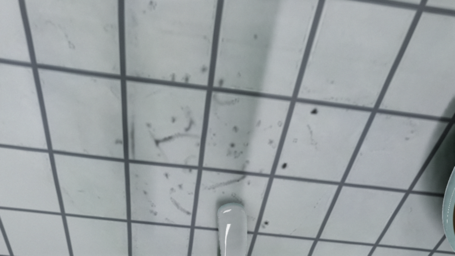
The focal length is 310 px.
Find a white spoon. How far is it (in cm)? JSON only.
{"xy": [235, 218], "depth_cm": 17.6}
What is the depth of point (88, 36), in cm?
13.0
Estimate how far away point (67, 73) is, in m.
0.139
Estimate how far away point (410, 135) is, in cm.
15.6
